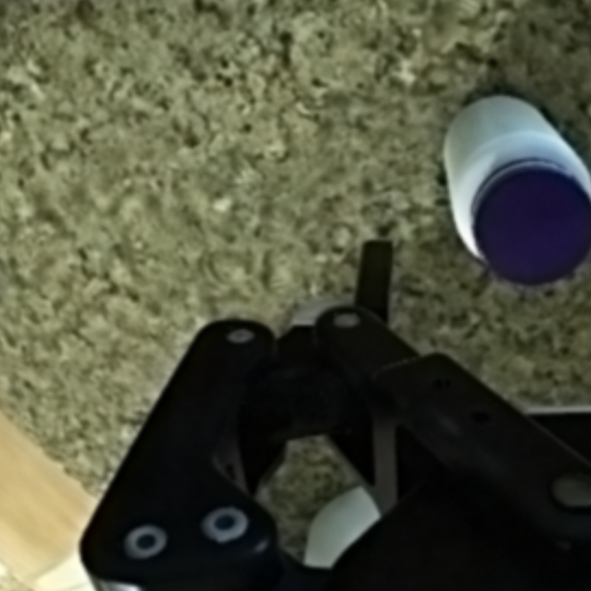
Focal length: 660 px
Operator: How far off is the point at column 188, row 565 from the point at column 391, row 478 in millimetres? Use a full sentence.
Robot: The distance from the point at column 391, row 478 to the point at column 188, row 565 is 40 mm.
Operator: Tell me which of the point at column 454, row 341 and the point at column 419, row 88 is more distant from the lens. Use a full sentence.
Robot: Out of the point at column 454, row 341 and the point at column 419, row 88, the one further from the camera is the point at column 454, row 341.
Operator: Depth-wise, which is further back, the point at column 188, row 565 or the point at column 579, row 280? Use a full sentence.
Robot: Depth comparison of the point at column 188, row 565 and the point at column 579, row 280: the farther is the point at column 579, row 280.
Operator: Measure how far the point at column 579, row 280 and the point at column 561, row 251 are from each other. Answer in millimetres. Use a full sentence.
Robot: Measured point to point, the point at column 579, row 280 and the point at column 561, row 251 are 126 mm apart.
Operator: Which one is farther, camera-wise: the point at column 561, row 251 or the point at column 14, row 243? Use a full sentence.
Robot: Comparing how far the point at column 561, row 251 and the point at column 14, row 243 are from the camera, the farther is the point at column 14, row 243.
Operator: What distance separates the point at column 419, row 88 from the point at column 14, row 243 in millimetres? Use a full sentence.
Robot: A string stretched from the point at column 419, row 88 to the point at column 14, row 243 would measure 237 mm.
